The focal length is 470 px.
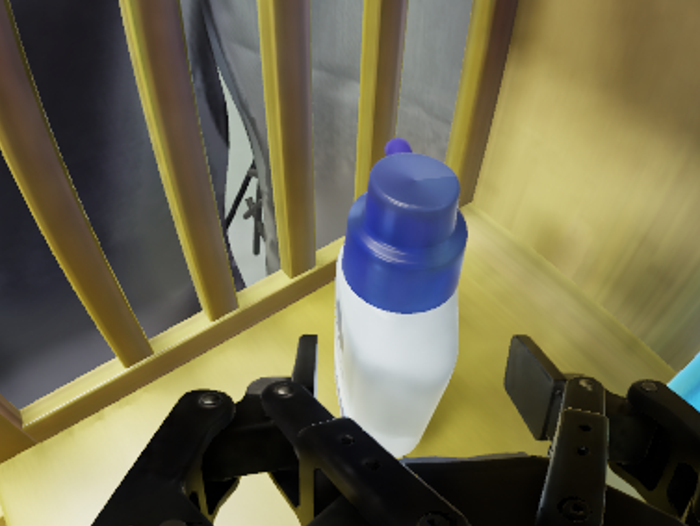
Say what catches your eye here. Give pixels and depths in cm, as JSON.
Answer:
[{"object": "white bottle", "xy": [400, 363], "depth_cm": 14.3}]

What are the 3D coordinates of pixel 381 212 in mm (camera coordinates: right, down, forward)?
(8, -13, 125)

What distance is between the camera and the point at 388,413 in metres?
0.160

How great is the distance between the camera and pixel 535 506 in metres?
0.076

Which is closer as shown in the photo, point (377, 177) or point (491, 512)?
point (491, 512)

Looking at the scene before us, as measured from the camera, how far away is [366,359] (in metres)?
0.147

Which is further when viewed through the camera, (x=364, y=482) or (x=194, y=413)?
(x=194, y=413)

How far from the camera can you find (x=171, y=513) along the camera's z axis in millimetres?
70

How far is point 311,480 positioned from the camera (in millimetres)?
91

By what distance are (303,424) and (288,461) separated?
0.022 metres

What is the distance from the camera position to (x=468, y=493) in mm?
81

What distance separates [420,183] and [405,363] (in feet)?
0.181

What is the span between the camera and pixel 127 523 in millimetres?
65

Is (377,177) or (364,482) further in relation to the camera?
(377,177)

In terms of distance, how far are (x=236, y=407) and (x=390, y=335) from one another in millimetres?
52

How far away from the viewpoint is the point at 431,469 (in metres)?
0.089

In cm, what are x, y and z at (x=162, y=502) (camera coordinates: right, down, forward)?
(-3.3, 4.3, 7.2)

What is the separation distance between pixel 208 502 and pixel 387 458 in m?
0.050
